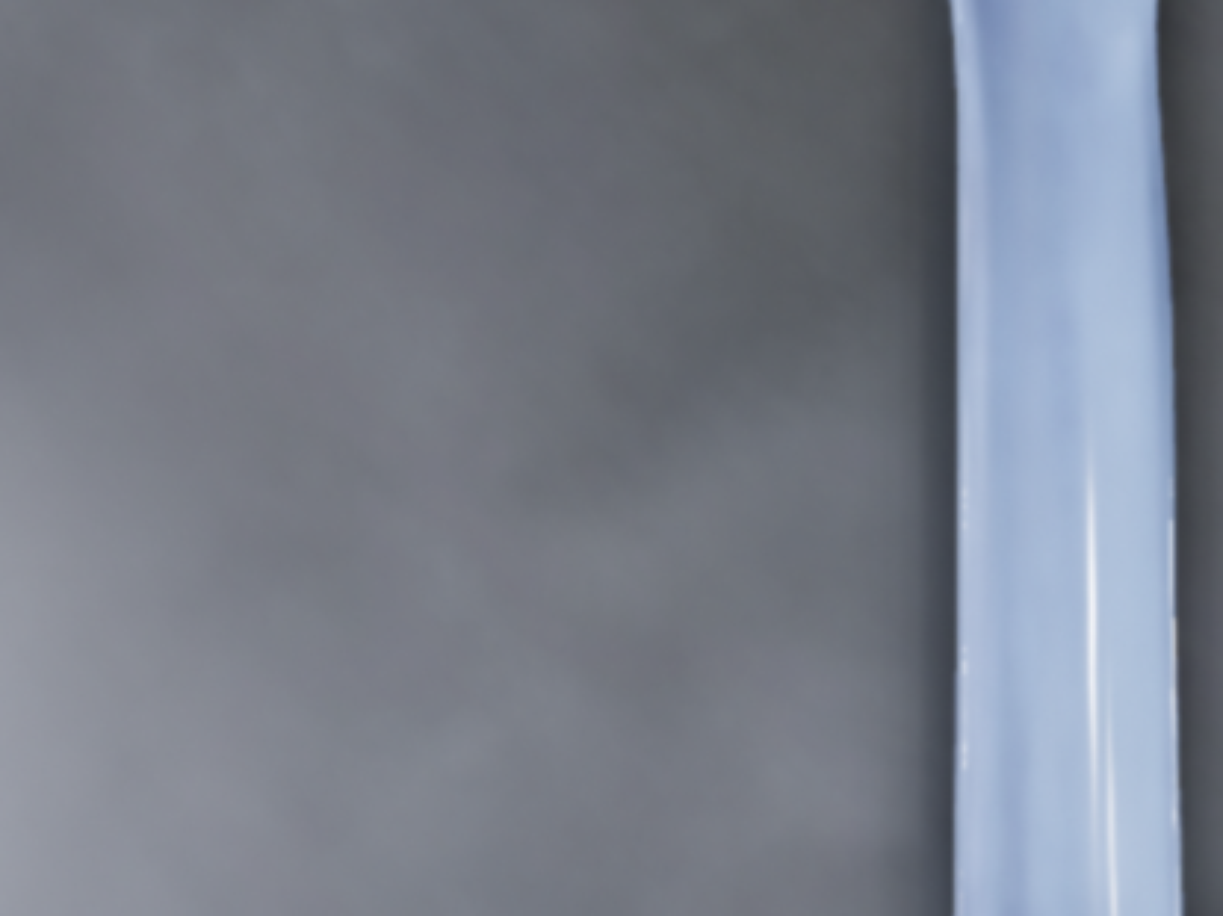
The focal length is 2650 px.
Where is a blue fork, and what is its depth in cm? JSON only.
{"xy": [1085, 749], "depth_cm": 19.2}
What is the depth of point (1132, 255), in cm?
19.4
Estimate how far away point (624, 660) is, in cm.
19.8
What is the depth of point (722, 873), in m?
0.20
